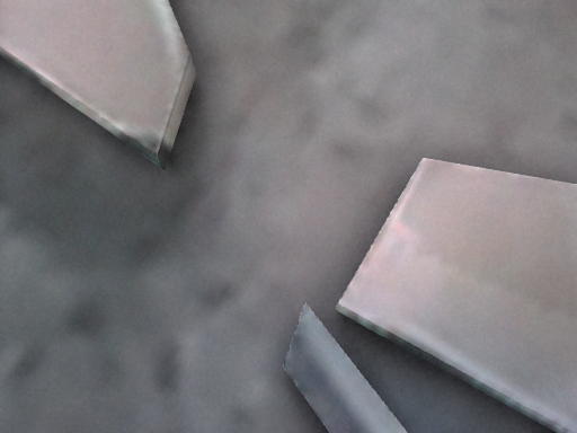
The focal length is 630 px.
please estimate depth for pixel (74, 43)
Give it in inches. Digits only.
5.0
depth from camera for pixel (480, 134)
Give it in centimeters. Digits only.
13.3
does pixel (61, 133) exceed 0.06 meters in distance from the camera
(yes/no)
yes
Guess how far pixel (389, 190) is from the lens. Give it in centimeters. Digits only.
12.9
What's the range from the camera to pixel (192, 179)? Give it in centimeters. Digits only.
13.0
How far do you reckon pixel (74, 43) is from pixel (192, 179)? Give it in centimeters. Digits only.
3.6
